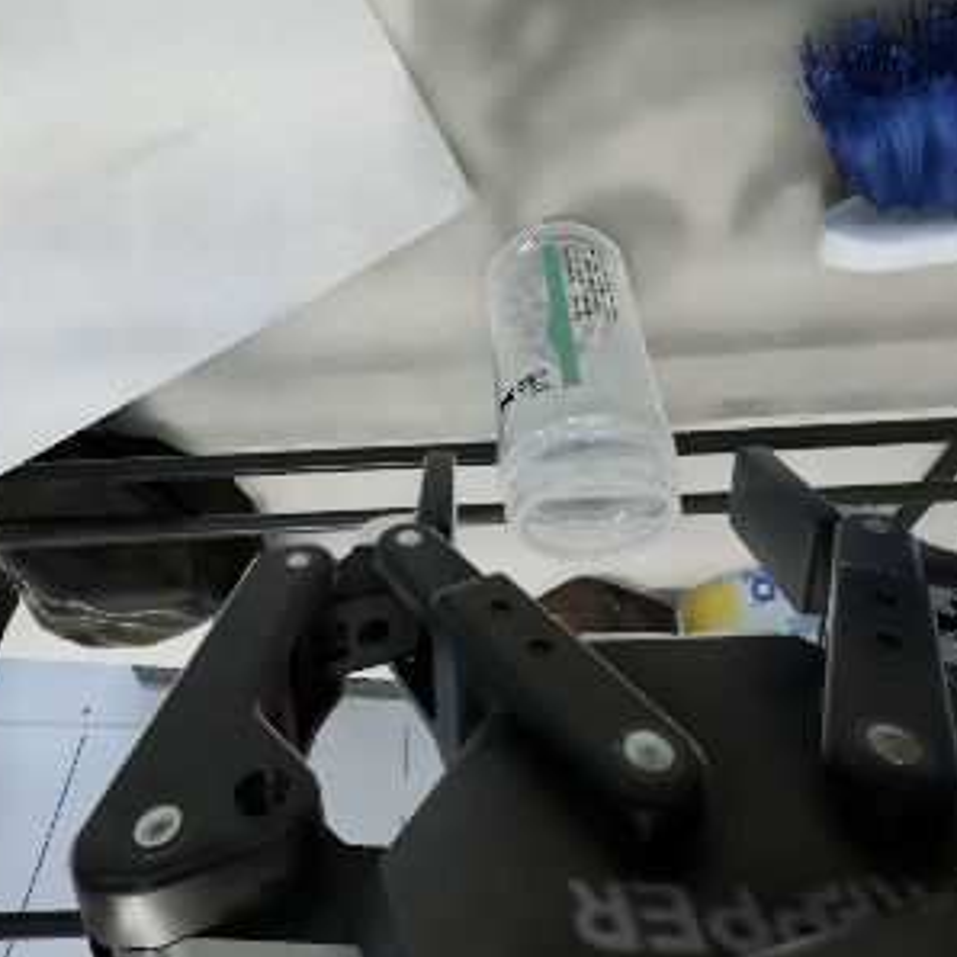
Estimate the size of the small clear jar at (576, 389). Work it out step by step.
Actual size ≈ 10.6 cm
Edges: (553, 221), (601, 561)
Size in the image = √((601 − 553)² + (561 − 221)²) = 343 px
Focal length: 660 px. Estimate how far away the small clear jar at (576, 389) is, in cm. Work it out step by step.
Depth = focal length × actual size / size in the image = 660 × 10.6 / 343 = 20.4 cm
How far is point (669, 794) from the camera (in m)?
0.063
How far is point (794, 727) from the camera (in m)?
0.078
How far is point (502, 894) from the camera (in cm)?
6.1
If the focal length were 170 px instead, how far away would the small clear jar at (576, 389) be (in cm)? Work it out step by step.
Depth = focal length × actual size / size in the image = 170 × 10.6 / 343 = 5.3 cm
